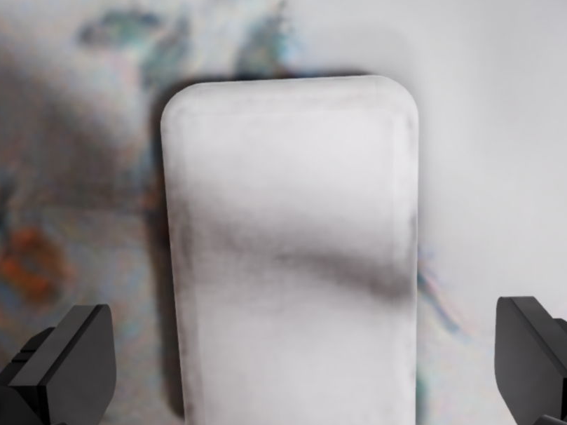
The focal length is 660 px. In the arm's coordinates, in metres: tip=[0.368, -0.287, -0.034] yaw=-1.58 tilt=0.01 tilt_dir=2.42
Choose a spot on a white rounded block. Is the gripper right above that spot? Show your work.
White rounded block: at (304, 362)
Spot straight below the gripper: (303, 294)
Offset right in the image ~ 0.000 m
Offset up in the image ~ -0.019 m
Image right, in the arm's axes = (cos(yaw), sin(yaw)) = (cos(-1.58), sin(-1.58)) = (-0.009, -1.000)
Image up, in the arm's axes = (-sin(yaw), cos(yaw)) = (1.000, -0.009)
Move = offset right * image right + offset up * image up = 0.000 * (-0.009, -1.000) + (-0.019) * (1.000, -0.009) = (-0.019, 0.000) m
Target = tip + move = (0.368, -0.287) + (-0.019, 0.000) = (0.349, -0.287) m
Distance to move = sqrt((-0.019)**2 + 0.000**2) = 0.019 m
Lined up (within 0.02 m)? 0.019 < 0.02, so yes
